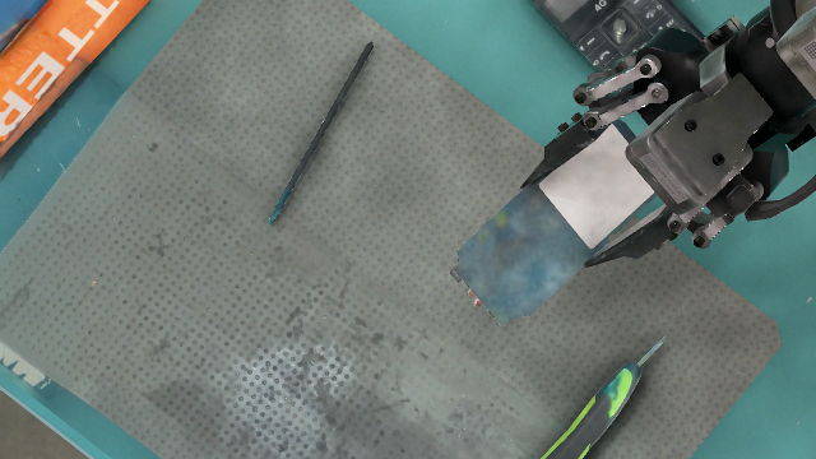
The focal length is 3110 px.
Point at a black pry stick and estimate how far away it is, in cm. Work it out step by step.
Position in the image: (279, 203)
Edge pixels: (269, 224), (372, 42)
Apparent size = √((372 − 269)² + (224 − 42)²) = 209 px
Actual size ≈ 11.2 cm
Depth = focal length × actual size / apparent size = 3110 × 11.2 / 209 = 166.7 cm
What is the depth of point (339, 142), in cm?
164.5
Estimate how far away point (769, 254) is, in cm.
163.2
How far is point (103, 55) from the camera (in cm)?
165.7
